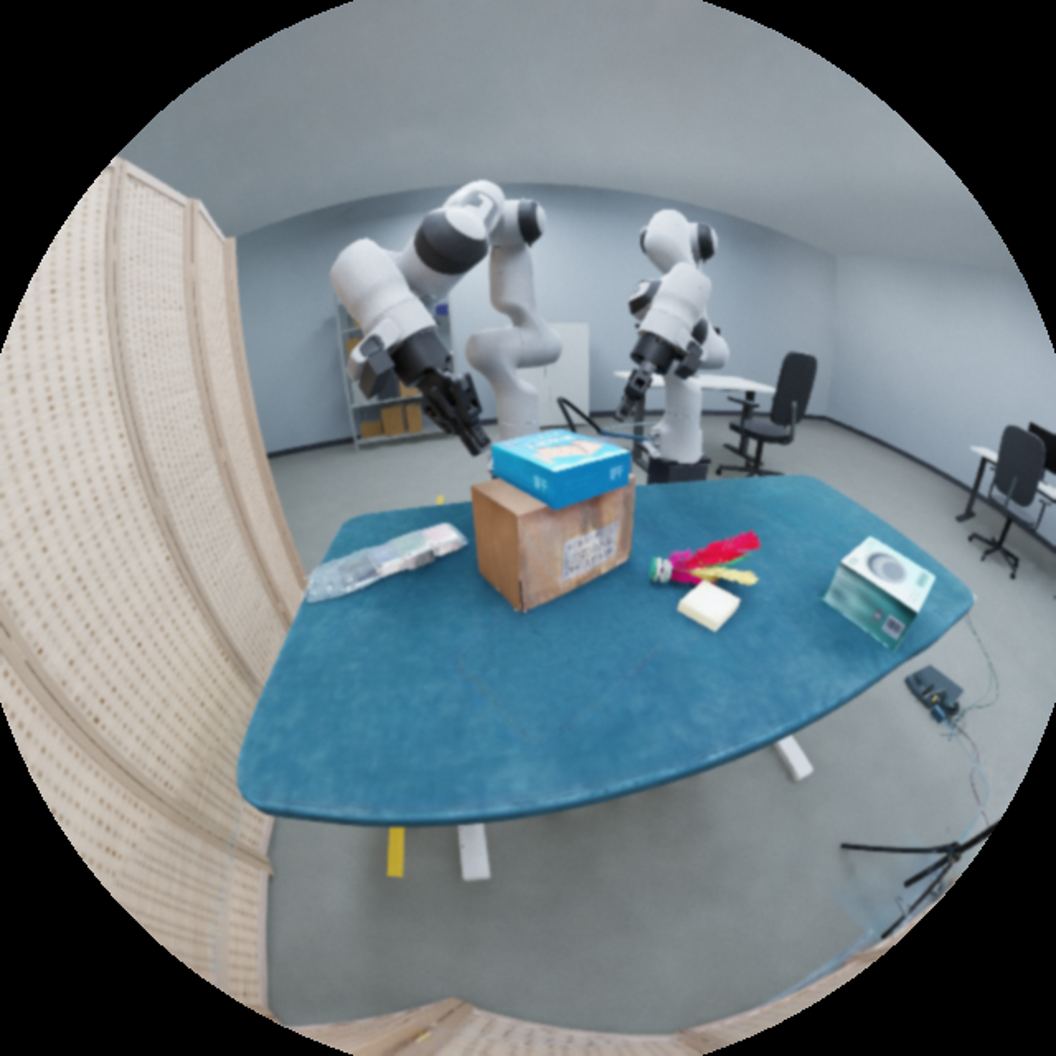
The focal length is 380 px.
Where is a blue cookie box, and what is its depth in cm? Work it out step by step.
Location: (528, 466)
Edges: (504, 480), (630, 453)
Size in the image = sqrt((630 - 504)**2 + (480 - 453)**2) = 129 px
Physical size ~ 18.9 cm
Depth = focal length * physical size / size in the image = 380 * 18.9 / 129 = 55.7 cm
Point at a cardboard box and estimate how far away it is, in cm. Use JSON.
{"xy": [523, 522], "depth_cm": 48.9}
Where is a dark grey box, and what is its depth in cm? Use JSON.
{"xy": [918, 678], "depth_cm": 91.6}
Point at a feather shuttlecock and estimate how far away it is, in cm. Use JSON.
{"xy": [690, 571], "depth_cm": 57.1}
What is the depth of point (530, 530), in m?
0.501
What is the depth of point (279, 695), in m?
0.405
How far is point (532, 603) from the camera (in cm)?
55.5
